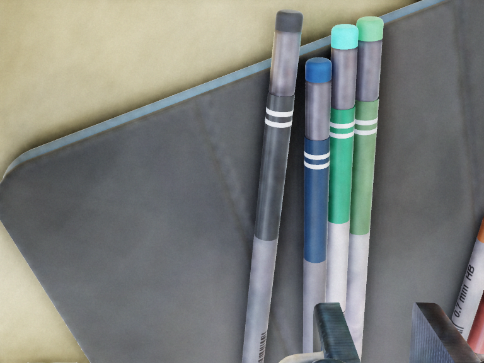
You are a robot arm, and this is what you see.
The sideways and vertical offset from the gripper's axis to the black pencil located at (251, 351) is 0.036 metres to the left and 0.019 metres down.
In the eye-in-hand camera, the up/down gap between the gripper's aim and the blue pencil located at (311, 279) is 0.007 metres up.
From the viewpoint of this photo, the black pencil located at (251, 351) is 0.195 metres away.
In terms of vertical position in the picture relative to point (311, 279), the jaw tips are further down.
